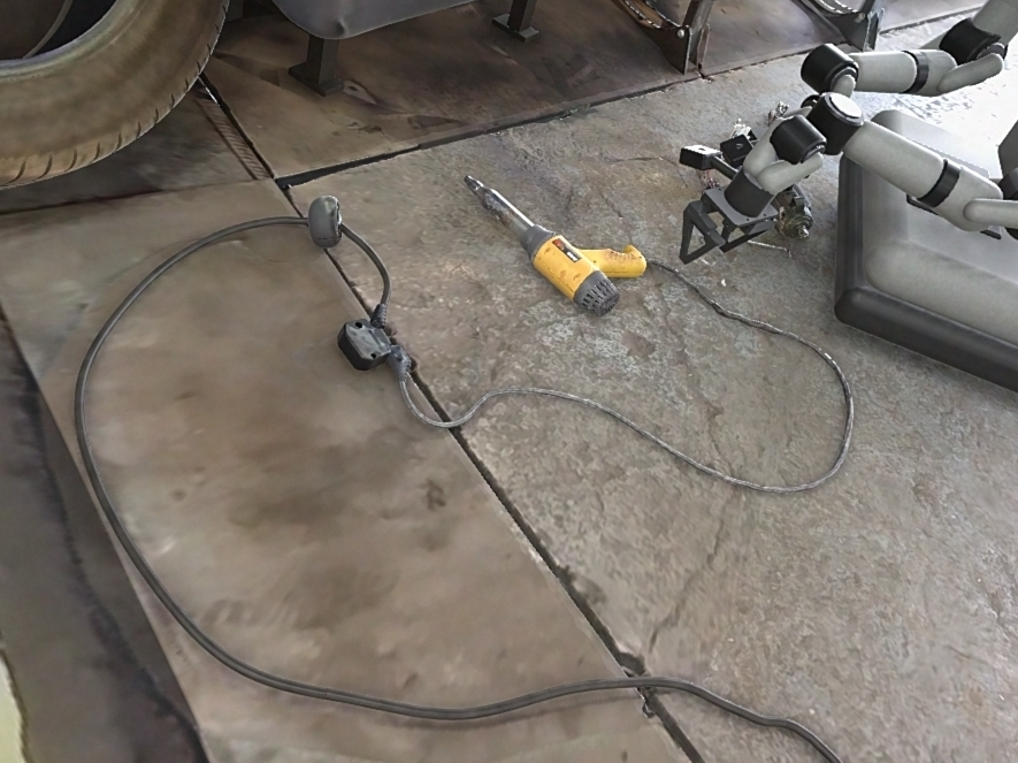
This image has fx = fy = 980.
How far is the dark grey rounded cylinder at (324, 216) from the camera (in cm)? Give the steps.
True span ≈ 6.8 cm
Edges: (324, 195), (324, 248)
Span in pixels = 248 − 195 = 53 px
Distance from the camera = focal length × true span ÷ span in pixels = 980 × 6.8 ÷ 53 = 125.7 cm
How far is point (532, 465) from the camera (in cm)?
115.0
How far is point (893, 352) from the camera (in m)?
1.51
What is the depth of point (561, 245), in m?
1.37
